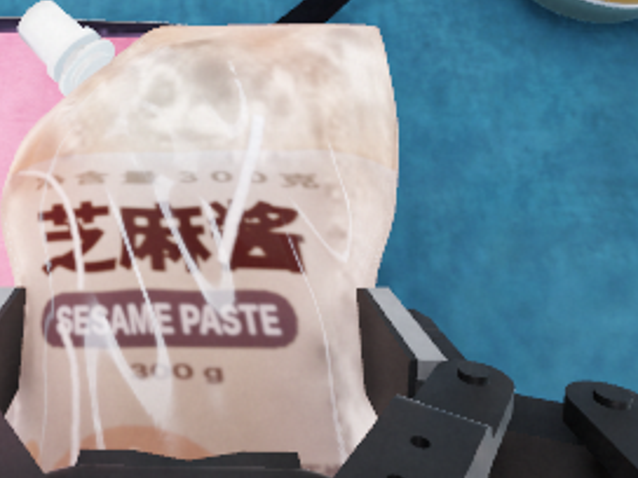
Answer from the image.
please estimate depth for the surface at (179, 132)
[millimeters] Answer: About 146 mm.
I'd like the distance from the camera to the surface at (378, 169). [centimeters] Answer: About 16.4 cm.
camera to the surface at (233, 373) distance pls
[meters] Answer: About 0.134 m.
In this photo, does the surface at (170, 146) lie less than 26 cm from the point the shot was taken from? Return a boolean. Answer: True
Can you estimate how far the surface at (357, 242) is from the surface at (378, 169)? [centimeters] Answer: About 2.2 cm.
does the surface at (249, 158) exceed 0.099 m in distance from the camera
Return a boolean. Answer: True
